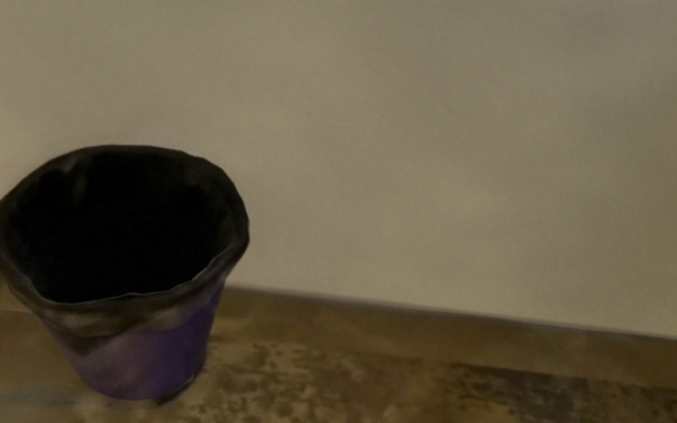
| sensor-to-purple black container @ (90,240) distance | 1179 mm |
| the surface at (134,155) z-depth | 1131 mm |
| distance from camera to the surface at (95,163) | 1125 mm |
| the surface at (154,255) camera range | 1238 mm |
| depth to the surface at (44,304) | 917 mm |
